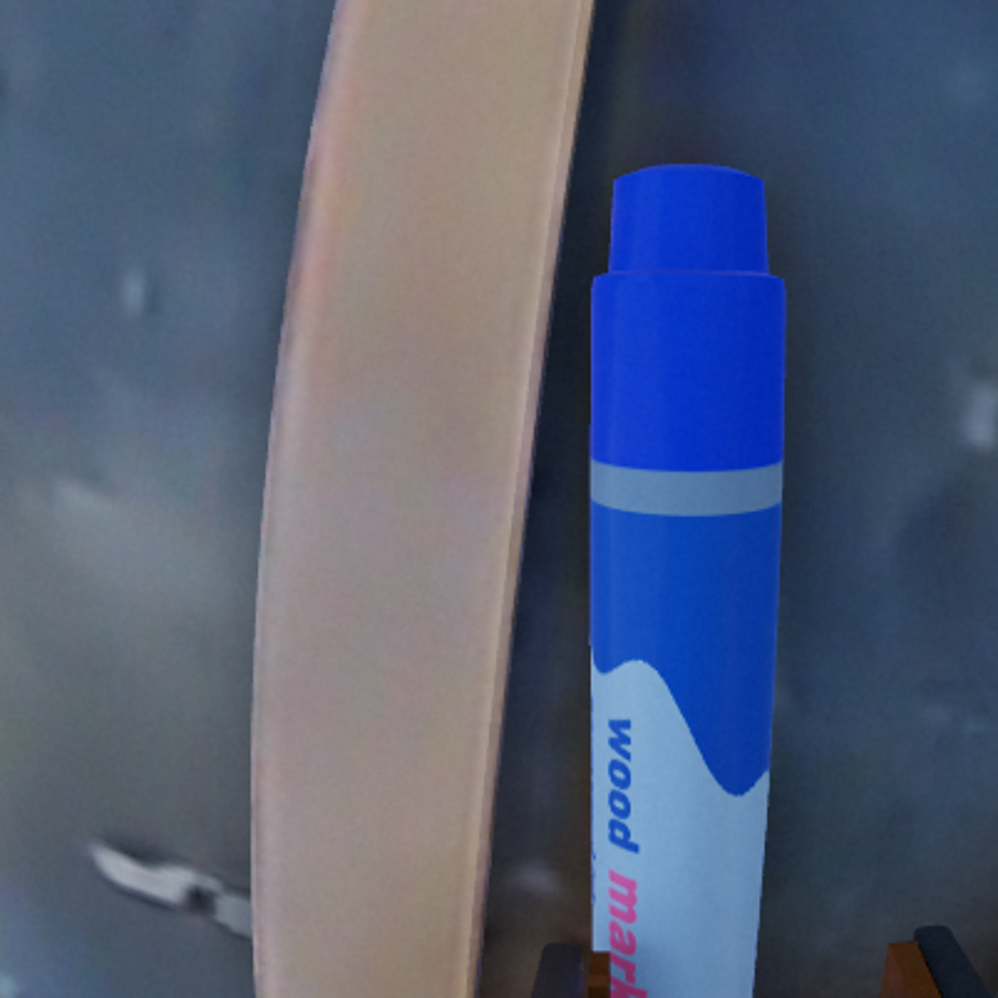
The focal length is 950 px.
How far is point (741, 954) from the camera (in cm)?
9.0
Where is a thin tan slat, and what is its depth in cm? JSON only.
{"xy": [391, 587], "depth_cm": 9.4}
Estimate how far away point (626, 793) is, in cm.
8.8
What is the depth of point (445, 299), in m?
0.09
